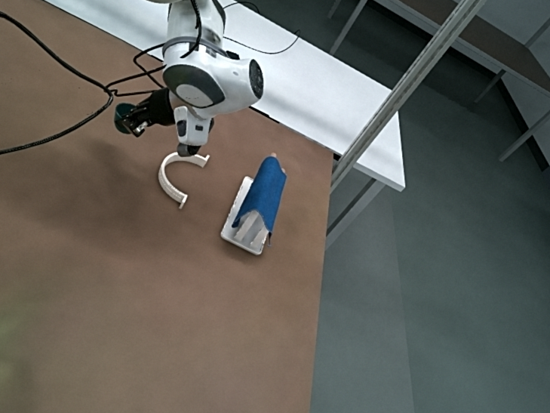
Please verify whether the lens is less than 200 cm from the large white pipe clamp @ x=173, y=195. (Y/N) Y
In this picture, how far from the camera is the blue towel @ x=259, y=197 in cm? approx. 97.9 cm
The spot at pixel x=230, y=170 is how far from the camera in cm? approx. 120.5 cm
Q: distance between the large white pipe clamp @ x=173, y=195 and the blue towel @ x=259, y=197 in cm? approx. 21.1 cm
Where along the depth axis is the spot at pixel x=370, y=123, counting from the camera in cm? approx. 139.5 cm
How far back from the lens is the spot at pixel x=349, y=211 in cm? approx. 172.5 cm
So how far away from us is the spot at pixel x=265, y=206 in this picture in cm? approx. 97.4 cm
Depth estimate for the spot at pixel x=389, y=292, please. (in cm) approx. 228.9 cm
